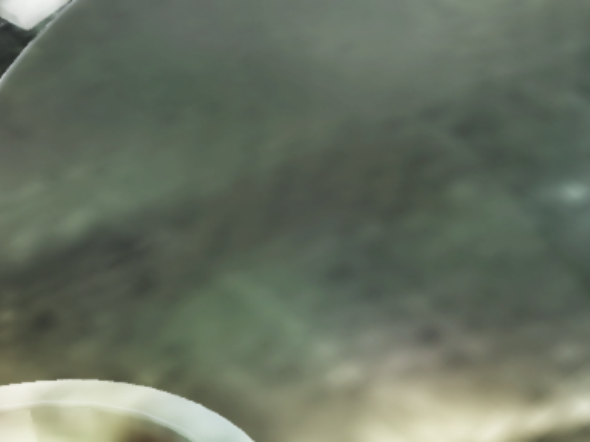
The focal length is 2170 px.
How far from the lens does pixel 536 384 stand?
0.356m

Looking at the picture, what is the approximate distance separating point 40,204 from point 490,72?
0.089 meters

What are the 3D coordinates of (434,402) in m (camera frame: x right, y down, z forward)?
(0.023, 0.030, 0.355)

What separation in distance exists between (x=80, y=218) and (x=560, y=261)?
9.0 cm

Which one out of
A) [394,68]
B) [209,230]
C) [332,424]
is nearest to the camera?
[332,424]

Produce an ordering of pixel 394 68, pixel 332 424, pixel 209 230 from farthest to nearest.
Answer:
pixel 394 68 > pixel 209 230 > pixel 332 424

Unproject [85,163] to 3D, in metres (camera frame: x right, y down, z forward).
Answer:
(-0.040, -0.011, 0.413)

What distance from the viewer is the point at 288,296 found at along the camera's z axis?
0.375 m

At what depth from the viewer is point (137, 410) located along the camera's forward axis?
0.259 meters

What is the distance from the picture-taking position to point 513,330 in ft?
1.196

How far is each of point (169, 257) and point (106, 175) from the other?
0.029 metres

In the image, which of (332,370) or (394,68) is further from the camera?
(394,68)

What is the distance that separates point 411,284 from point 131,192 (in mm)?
61

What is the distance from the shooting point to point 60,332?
37.9 centimetres

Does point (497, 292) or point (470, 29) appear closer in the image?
point (497, 292)

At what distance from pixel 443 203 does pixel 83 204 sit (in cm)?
6.8

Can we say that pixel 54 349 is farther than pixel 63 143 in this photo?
No

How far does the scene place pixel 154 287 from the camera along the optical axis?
1.255ft

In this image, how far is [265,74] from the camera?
423 mm

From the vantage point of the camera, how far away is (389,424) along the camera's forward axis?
0.352m

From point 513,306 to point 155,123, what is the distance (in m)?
0.088

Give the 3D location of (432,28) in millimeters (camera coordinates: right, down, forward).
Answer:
(27, -38, 426)

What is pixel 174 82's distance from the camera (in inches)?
16.81
